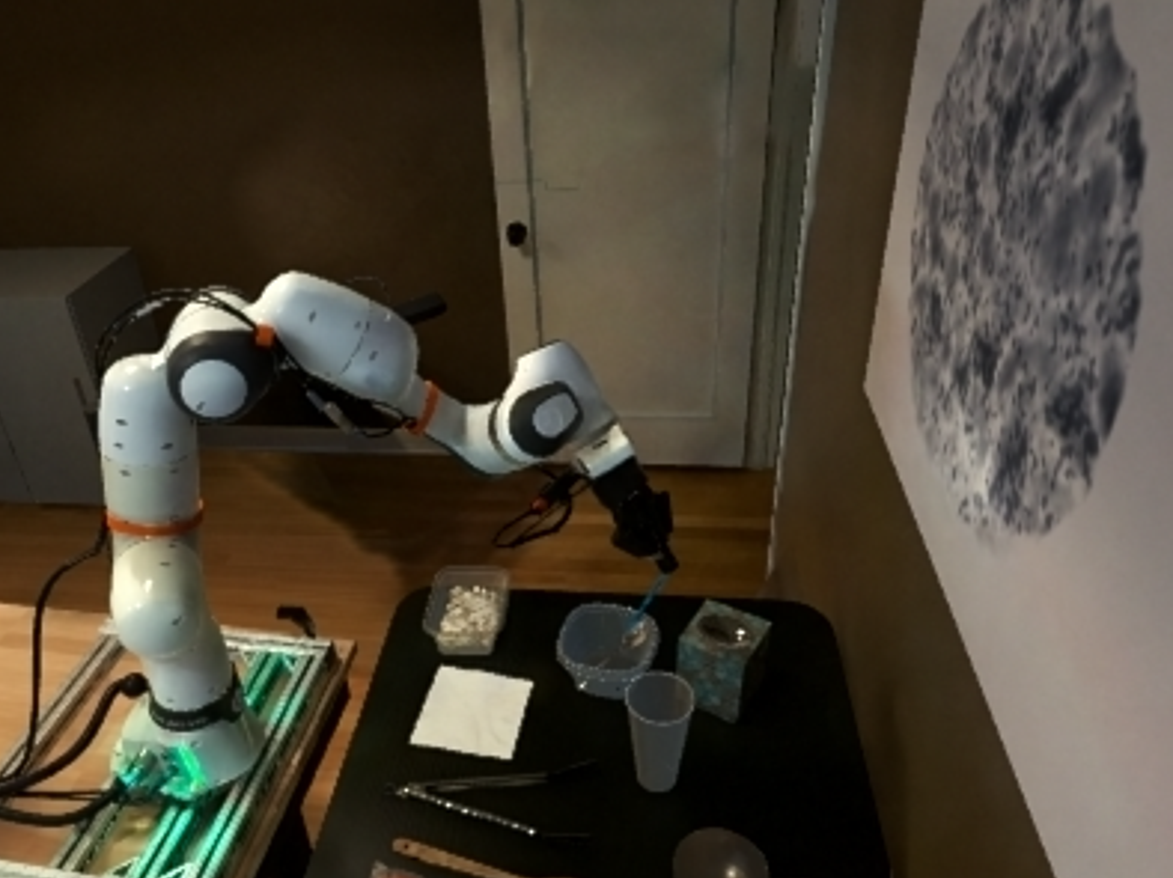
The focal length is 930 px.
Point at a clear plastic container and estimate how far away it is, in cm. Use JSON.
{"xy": [605, 626], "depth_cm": 162.1}
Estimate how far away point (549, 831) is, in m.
1.340
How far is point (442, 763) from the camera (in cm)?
145.7
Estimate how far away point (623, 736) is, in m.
1.476
